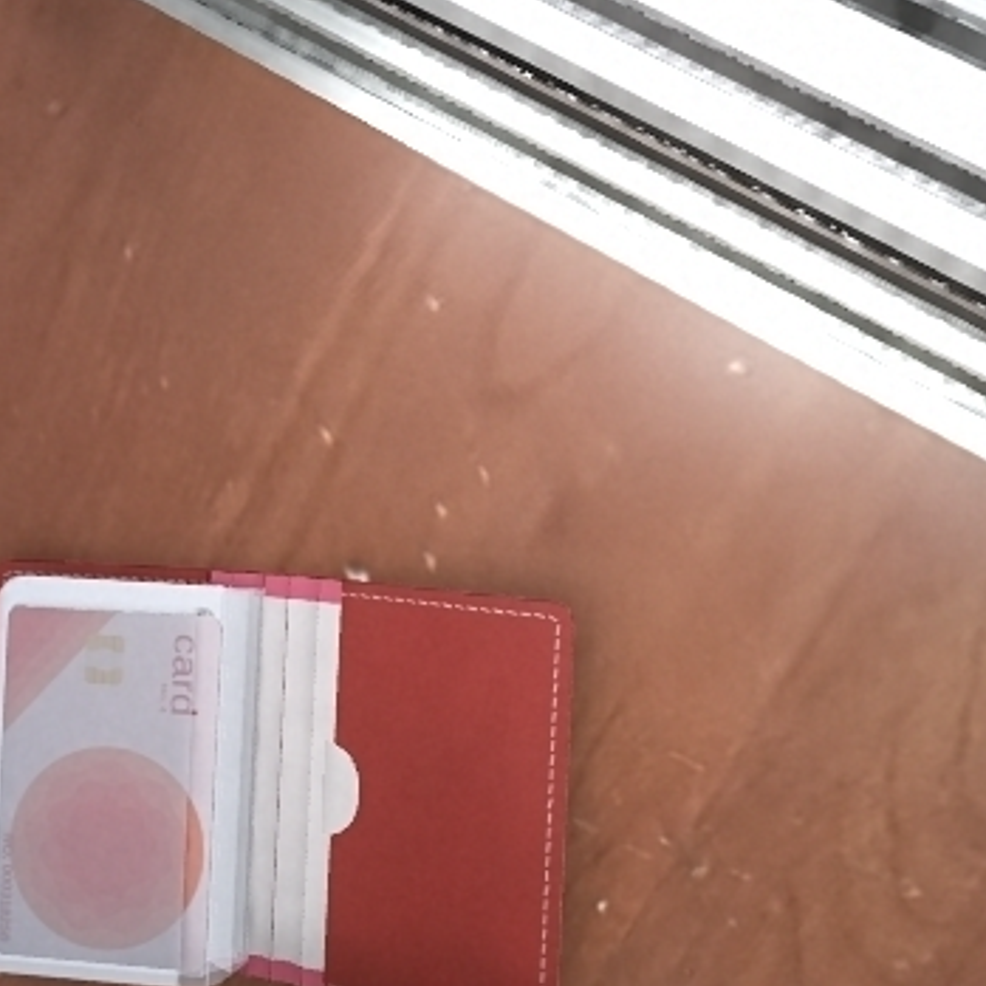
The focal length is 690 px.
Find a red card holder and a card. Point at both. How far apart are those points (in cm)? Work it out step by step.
Red card holder: at (331, 863), depth ~ 17.2 cm
Card: at (204, 719), depth ~ 16.7 cm
Offset in the image plane ~ 4.8 cm
Depth offset = 17.2 - 16.7 = 0.5 cm
Straight-line distance = sqrt(offset in the image plane**2 + depth offset**2) = sqrt(4.8**2 + 0.5**2) = 4.8 cm
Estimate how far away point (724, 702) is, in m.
0.166
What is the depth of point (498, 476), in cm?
17.4
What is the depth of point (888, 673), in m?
0.162
